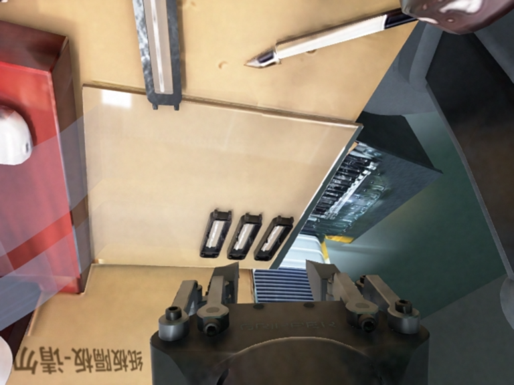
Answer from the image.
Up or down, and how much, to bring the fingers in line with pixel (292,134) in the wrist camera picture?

10.0 centimetres up

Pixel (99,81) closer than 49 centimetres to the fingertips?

Yep

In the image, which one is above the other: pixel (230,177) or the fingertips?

Pixel (230,177)

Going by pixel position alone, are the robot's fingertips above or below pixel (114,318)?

Above

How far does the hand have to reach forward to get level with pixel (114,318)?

27.5 centimetres

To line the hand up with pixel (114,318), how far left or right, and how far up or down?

22.6 centimetres to the left, 17.1 centimetres down

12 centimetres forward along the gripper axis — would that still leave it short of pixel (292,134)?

Yep

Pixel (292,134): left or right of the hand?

Right

